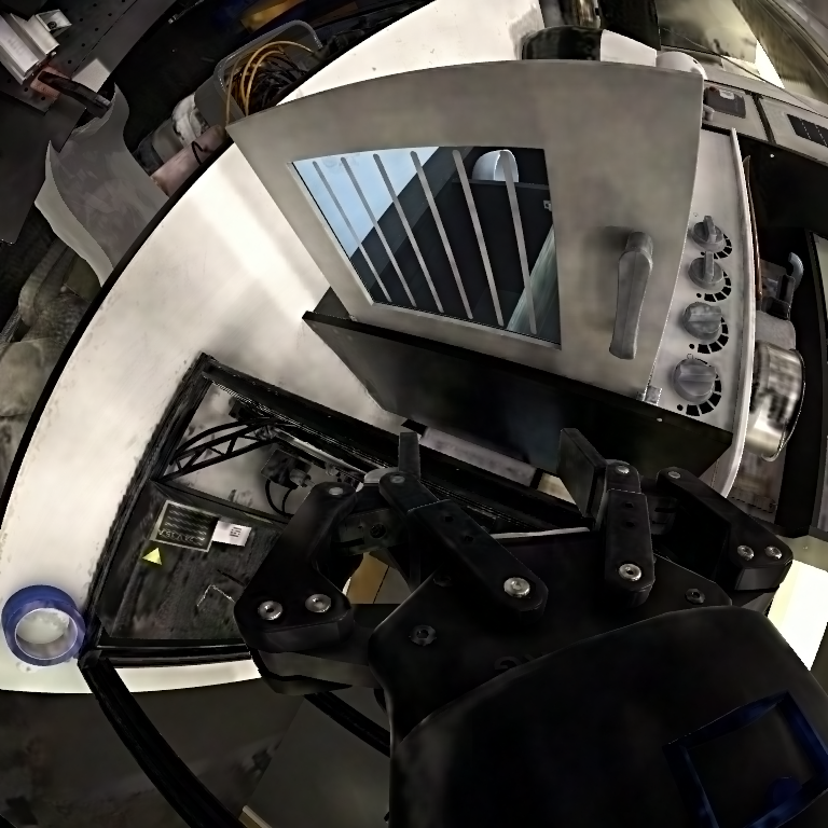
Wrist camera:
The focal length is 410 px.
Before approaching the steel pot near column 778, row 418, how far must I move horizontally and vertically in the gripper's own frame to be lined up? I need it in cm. Aligning the claw with the steel pot near column 778, row 418 in the end effector's frame takes 30.0 centimetres right and 2.3 centimetres down.
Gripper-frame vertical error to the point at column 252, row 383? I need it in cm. For the arm to point straight at the point at column 252, row 383, its up/down shift in the tool frame is 2.2 centimetres down.
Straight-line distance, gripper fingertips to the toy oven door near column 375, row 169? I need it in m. Around 0.213 metres to the toy oven door near column 375, row 169.
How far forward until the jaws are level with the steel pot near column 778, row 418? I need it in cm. 8.6 centimetres in the pointing direction.
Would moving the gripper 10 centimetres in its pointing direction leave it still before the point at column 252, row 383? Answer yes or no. Yes.
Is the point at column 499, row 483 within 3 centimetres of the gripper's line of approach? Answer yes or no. No.
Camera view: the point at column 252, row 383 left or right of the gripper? The answer is left.
